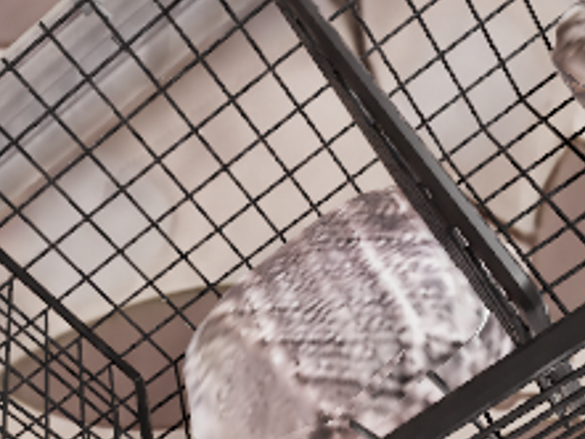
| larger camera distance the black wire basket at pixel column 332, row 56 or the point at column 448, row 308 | point at column 448, row 308 |
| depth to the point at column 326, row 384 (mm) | 187 |
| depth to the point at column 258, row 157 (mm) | 301 |
